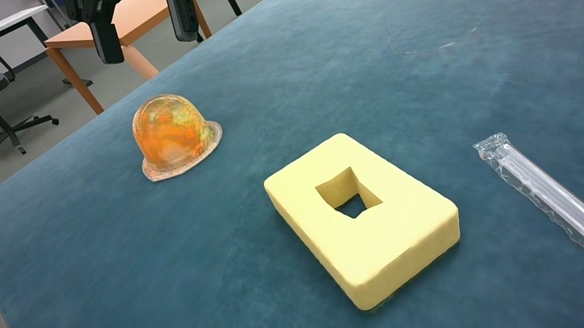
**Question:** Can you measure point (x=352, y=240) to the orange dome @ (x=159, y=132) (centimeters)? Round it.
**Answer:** About 22 centimetres apart.

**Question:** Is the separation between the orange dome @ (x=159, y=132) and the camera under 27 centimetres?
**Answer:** No.

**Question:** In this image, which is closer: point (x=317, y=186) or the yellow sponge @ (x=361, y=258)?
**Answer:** the yellow sponge @ (x=361, y=258)

